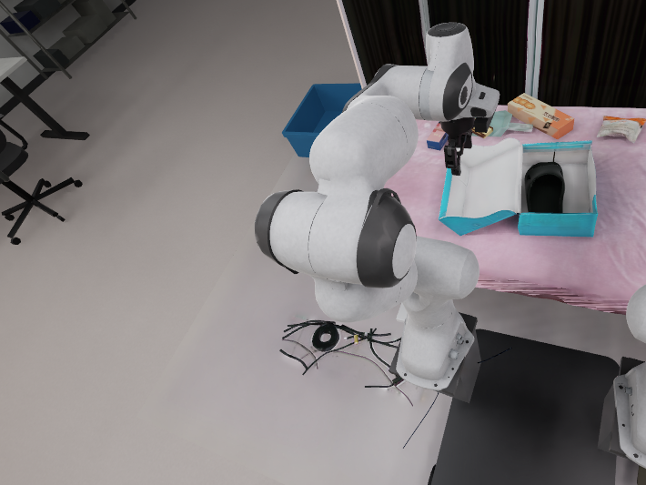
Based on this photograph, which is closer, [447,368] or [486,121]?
[486,121]

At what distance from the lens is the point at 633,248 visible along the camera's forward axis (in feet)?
3.277

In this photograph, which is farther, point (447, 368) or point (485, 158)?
point (485, 158)

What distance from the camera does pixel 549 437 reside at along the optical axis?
4.288 feet

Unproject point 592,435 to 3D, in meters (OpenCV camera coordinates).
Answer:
(0.881, 0.624, 1.261)

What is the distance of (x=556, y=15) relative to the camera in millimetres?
1388

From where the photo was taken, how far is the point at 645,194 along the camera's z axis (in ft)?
3.505

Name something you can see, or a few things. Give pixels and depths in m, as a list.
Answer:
- dark slipper (545, 183): 1.184 m
- shoe box (487, 195): 1.206 m

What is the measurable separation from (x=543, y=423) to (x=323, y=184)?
1295 mm

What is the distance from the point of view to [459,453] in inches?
54.63

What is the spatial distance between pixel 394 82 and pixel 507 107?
0.914 meters

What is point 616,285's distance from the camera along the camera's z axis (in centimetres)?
96.7

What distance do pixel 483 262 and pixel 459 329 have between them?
25.6 centimetres

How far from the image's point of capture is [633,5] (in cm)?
124.2

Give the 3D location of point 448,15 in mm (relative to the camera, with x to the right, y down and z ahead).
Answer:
(539, -951, 1695)

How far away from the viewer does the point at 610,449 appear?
0.785 metres

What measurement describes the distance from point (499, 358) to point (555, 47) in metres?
1.194

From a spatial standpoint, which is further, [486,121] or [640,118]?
[640,118]
